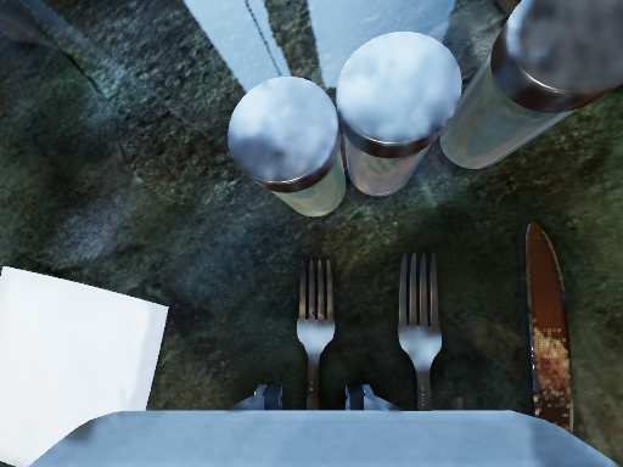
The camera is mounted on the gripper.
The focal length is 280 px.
Query: Pick the farther one: the point at (271,110) or the fork at pixel (425,335).
Result: Looks like the fork at pixel (425,335).
Query: Is the table knife at pixel (546,324) nearer the camera than the point at (189,466) is? True or false?
Result: false
Query: Which one is closer up, the point at (100,462) or the point at (108,341)?
Result: That would be the point at (100,462).
